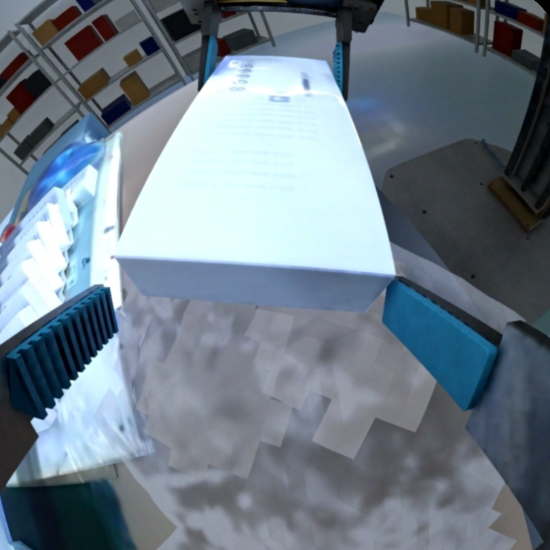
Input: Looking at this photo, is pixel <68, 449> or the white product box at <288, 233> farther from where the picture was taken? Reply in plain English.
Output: Given pixel <68, 449> and the white product box at <288, 233>, the farther one from the lens is pixel <68, 449>.
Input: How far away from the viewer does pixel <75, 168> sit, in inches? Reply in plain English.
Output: The distance between the lens and pixel <75, 168> is 18 in.
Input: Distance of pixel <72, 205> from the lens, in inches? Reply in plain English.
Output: Looking through the camera, pixel <72, 205> is about 16 in away.
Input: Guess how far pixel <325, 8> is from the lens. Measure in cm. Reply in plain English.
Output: Looking through the camera, pixel <325, 8> is about 15 cm away.
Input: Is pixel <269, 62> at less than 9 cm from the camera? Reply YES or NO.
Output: NO.
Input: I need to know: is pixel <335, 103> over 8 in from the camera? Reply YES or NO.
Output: NO.
